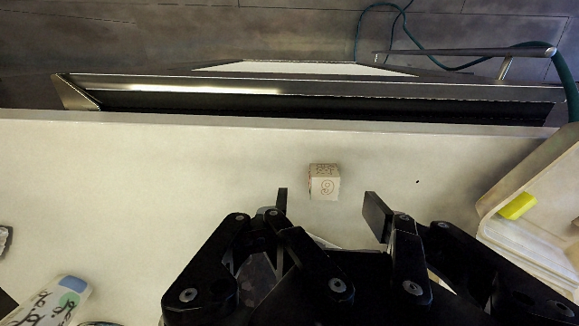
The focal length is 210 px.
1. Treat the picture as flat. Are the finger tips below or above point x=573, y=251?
above
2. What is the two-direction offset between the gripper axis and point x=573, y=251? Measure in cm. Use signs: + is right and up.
[34.1, -10.9]
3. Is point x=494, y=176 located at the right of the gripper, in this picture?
yes
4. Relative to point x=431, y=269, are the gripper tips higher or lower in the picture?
higher
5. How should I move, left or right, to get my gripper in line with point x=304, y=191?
left
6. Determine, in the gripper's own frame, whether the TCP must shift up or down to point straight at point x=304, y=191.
down
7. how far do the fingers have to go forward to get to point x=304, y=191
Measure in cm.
7.3
